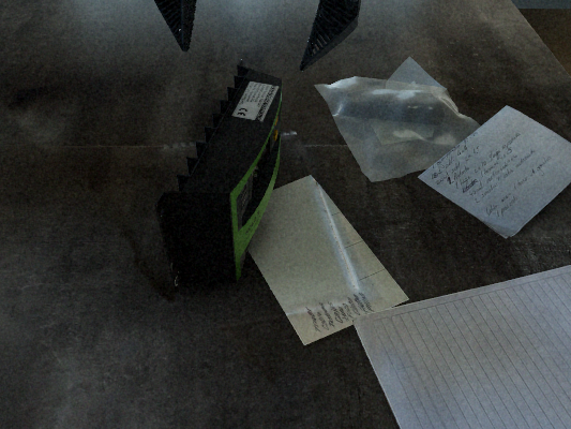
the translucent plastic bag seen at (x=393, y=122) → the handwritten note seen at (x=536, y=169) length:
15.1 cm
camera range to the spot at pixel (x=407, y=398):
35.9 cm
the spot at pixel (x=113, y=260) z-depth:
43.0 cm
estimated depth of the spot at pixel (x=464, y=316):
40.7 cm
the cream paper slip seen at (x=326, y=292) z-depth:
41.7 cm
